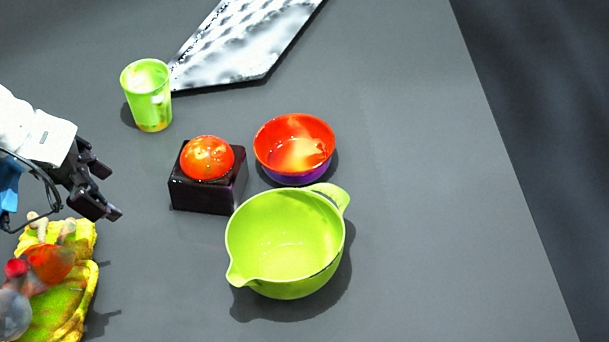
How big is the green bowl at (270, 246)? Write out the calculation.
True span ≈ 18.8 cm
Edge pixels: (225, 241), (344, 241)
Span in pixels = 344 − 225 = 119 px
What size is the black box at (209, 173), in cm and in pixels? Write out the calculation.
True span ≈ 13.6 cm
Edge pixels: (197, 213), (221, 138)
Span in pixels = √((221 − 197)² + (213 − 138)²) = 79 px
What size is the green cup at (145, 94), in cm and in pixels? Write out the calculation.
True span ≈ 13.2 cm
Edge pixels: (144, 59), (147, 131)
Span in pixels = √((147 − 144)² + (131 − 59)²) = 72 px
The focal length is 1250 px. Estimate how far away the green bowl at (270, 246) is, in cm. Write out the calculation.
Distance from the camera = focal length × true span ÷ span in pixels = 1250 × 18.8 ÷ 119 = 197.5 cm
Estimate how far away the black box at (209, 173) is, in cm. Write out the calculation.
Distance from the camera = focal length × true span ÷ span in pixels = 1250 × 13.6 ÷ 79 = 215.2 cm
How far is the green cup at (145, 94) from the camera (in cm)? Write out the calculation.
Distance from the camera = focal length × true span ÷ span in pixels = 1250 × 13.2 ÷ 72 = 229.2 cm
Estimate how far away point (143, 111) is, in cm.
222.8
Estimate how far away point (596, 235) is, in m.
3.135
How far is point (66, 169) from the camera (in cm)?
176.7
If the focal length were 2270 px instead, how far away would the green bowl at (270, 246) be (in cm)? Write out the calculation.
Distance from the camera = focal length × true span ÷ span in pixels = 2270 × 18.8 ÷ 119 = 358.6 cm
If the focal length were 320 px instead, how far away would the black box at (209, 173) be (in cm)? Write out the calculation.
Distance from the camera = focal length × true span ÷ span in pixels = 320 × 13.6 ÷ 79 = 55.1 cm
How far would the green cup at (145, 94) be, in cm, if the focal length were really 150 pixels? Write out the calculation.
Distance from the camera = focal length × true span ÷ span in pixels = 150 × 13.2 ÷ 72 = 27.5 cm
